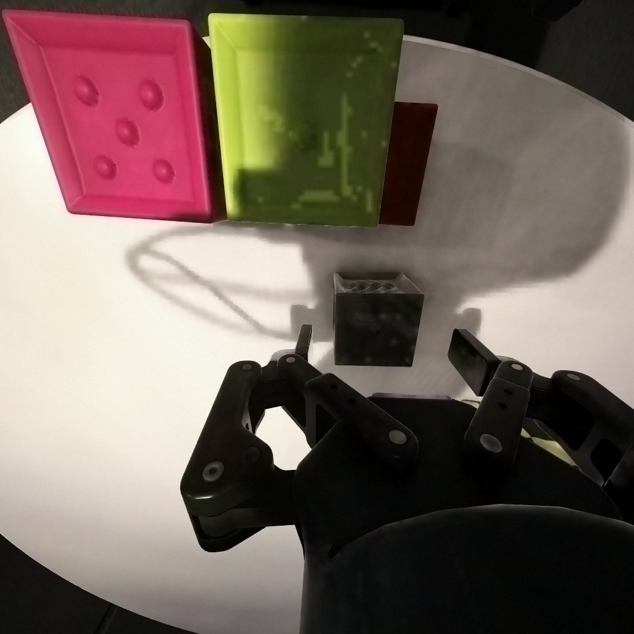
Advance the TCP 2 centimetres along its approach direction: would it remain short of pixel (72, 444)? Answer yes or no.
Yes.
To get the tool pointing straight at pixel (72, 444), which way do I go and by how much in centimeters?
34.0 centimetres to the left and 19.0 centimetres down.
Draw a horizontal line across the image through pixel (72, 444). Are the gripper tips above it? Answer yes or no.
Yes.
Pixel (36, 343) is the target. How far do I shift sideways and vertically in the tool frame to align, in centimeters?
31.8 centimetres to the left and 4.8 centimetres down.
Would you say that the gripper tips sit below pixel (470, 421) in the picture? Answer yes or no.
No.
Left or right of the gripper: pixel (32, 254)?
Left.
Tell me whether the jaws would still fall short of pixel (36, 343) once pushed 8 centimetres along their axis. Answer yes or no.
No.
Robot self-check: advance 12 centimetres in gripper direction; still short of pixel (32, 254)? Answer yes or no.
No.
